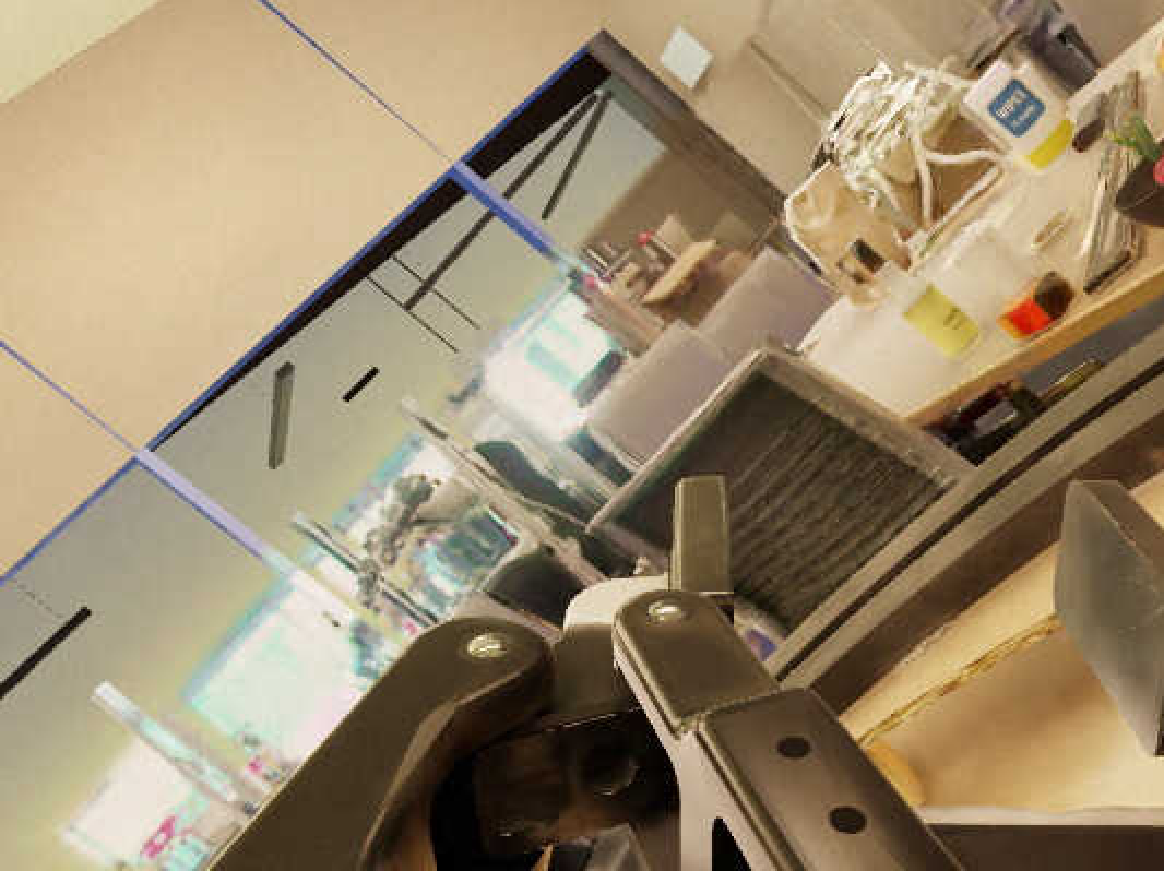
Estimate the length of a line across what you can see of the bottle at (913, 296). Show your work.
Actual size ≈ 23.9 cm
Opposite edges: (851, 241), (969, 346)
Size in the image = √((969 − 851)² + (346 − 241)²) = 158 px
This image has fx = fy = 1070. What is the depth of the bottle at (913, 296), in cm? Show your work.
Depth = focal length × actual size ÷ size in the image = 1070 × 23.9 ÷ 158 = 161.9 cm
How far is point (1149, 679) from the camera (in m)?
0.129
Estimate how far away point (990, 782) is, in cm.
43.4
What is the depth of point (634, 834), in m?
0.114
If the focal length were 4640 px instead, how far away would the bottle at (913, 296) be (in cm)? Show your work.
Depth = focal length × actual size ÷ size in the image = 4640 × 23.9 ÷ 158 = 701.9 cm
